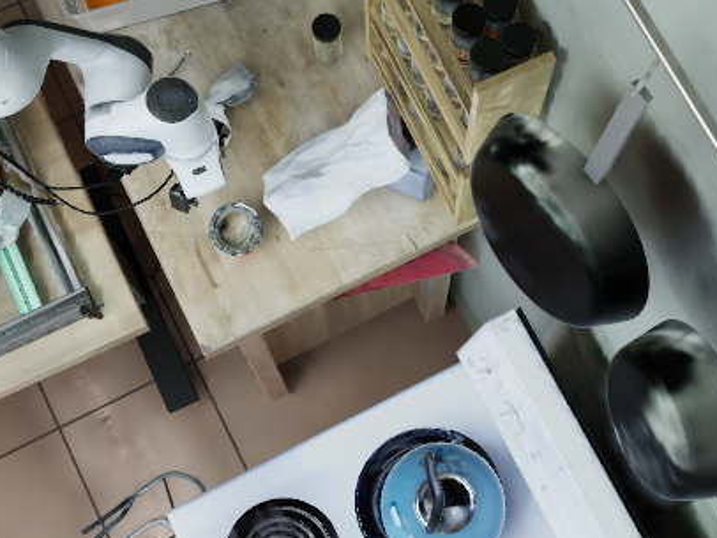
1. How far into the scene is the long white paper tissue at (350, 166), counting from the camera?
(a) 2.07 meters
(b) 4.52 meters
(a)
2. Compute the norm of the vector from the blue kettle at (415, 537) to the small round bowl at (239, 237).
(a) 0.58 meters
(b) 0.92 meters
(a)
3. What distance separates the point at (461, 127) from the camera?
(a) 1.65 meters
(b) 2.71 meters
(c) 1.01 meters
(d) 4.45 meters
(a)
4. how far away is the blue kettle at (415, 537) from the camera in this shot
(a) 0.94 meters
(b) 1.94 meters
(b)
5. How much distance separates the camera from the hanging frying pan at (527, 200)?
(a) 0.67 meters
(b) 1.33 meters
(b)
